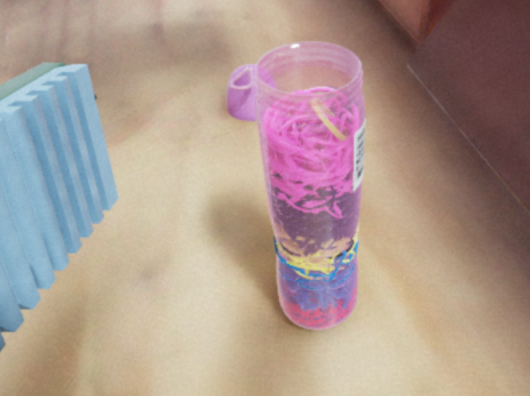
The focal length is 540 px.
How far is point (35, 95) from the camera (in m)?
0.072
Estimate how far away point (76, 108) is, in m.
0.081
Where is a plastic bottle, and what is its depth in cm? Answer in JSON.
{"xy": [301, 154], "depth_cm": 16.5}
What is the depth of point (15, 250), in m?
0.065
